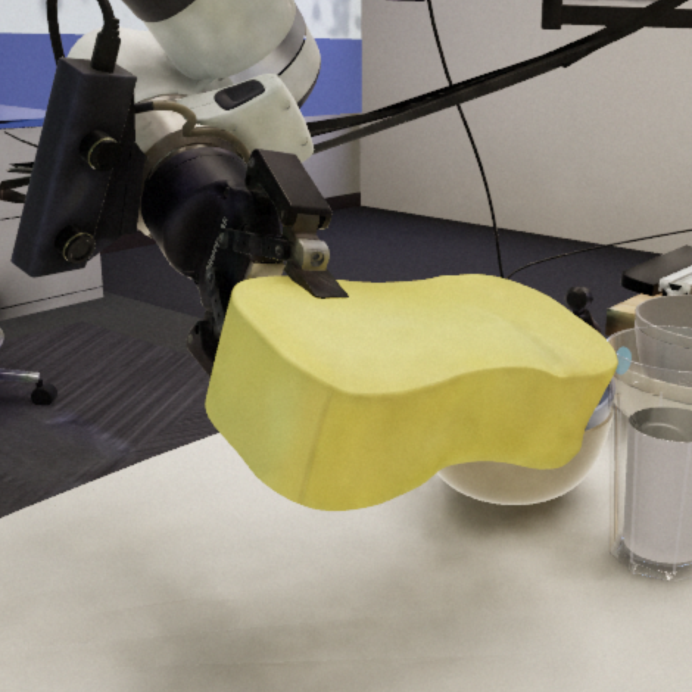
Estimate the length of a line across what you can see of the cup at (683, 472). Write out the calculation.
Physical span ≈ 16.4 cm
Edges: (683, 327), (683, 578)
Span in the image = 578 − 327 = 251 px
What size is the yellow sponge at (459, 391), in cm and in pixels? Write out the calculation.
Physical span ≈ 21.5 cm
Edges: (206, 395), (604, 389)
Span in the image = √((604 − 206)² + (395 − 389)²) = 398 px
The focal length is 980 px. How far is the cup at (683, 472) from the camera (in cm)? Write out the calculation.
Distance = focal length × physical span ÷ span in the image = 980 × 16.4 ÷ 251 = 64.0 cm
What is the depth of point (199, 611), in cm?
58.1
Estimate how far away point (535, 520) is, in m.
0.70
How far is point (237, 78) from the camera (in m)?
0.67
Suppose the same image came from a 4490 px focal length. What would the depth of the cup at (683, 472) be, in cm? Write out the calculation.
Distance = focal length × physical span ÷ span in the image = 4490 × 16.4 ÷ 251 = 293.4 cm
